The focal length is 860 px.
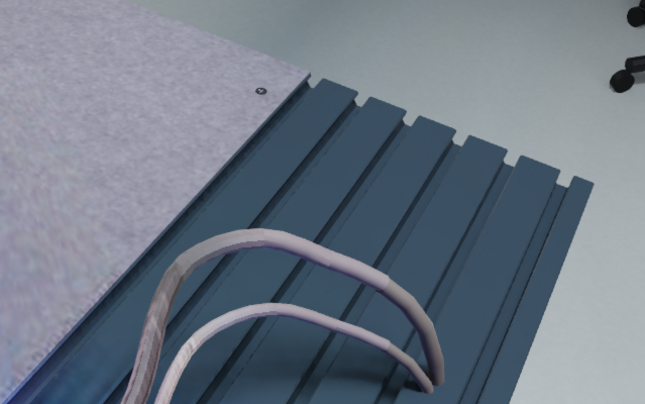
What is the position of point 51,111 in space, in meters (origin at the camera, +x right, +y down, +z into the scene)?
(-0.208, -0.069, 0.660)

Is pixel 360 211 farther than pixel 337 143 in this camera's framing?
No

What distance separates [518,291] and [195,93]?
0.30 m

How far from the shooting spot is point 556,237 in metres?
0.63

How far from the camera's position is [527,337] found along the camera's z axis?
0.56m

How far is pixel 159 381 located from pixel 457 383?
7.09 inches

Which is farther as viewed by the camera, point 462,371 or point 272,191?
point 272,191

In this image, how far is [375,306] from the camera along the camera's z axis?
22.06 inches

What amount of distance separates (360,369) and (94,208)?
0.711 feet

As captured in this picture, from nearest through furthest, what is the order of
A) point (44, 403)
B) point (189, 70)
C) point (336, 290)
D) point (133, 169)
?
point (44, 403), point (336, 290), point (133, 169), point (189, 70)

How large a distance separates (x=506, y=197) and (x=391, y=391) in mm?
202

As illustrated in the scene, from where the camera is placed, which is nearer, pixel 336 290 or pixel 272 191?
pixel 336 290

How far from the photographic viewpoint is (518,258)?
611 mm

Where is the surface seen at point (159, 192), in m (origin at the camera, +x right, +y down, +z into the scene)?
(-0.116, -0.007, 0.610)

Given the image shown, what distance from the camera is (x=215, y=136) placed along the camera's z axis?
663mm

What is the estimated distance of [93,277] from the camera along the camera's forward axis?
0.55m

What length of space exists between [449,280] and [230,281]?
15.7cm

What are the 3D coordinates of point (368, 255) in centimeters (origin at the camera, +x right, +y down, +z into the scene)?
(3.2, 3.7, 59.4)

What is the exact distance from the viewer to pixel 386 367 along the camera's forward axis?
1.724 ft

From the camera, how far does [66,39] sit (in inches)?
28.81

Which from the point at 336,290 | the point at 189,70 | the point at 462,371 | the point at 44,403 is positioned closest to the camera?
the point at 44,403

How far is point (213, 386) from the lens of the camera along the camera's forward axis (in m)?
0.51

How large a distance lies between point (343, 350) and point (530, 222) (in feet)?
0.64
